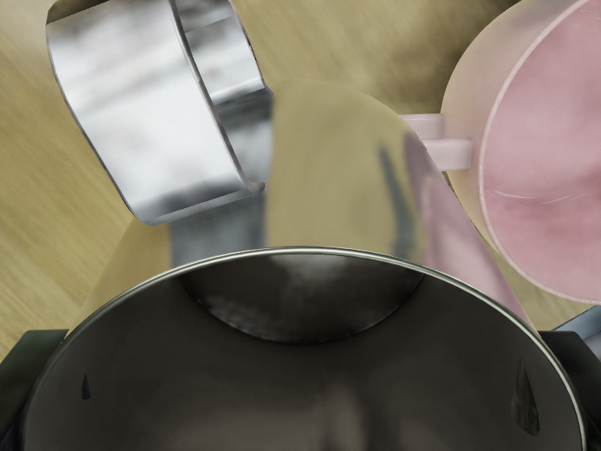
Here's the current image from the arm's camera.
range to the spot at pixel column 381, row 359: 13.6 cm
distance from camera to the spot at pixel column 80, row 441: 7.8 cm
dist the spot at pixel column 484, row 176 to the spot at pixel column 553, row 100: 4.9 cm
